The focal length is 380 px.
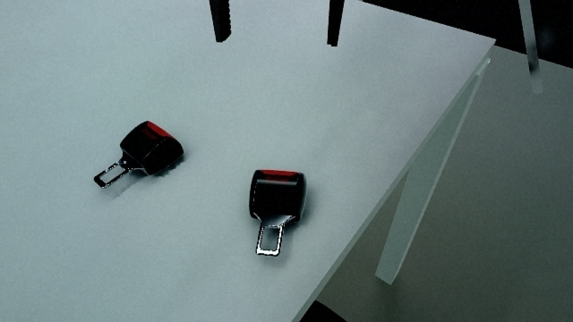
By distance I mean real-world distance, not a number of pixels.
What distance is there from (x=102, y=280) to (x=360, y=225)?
229mm

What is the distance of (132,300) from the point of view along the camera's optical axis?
0.307 metres

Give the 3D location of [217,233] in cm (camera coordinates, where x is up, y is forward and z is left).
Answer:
(-6.7, 34.5, 6.4)

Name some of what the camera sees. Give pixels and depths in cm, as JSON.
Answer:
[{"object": "black buckle", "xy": [270, 200], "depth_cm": 33.6}]

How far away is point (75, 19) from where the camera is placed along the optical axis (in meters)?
0.624

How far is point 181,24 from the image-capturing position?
0.600 m

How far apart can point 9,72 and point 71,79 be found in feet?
0.319

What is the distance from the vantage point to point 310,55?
1.738ft

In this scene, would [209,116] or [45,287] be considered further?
[209,116]

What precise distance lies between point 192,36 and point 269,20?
12.4 centimetres

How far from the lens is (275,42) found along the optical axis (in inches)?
21.89

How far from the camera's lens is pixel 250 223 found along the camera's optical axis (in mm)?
352

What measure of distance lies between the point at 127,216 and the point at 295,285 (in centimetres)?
17.6

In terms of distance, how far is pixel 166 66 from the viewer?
0.525 metres

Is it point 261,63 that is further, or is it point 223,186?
point 261,63

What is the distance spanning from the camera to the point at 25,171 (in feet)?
1.328

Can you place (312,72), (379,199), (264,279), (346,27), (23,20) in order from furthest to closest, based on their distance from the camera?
(23,20) → (346,27) → (312,72) → (379,199) → (264,279)

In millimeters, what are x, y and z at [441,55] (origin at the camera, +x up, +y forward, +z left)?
(147, 520, -215)
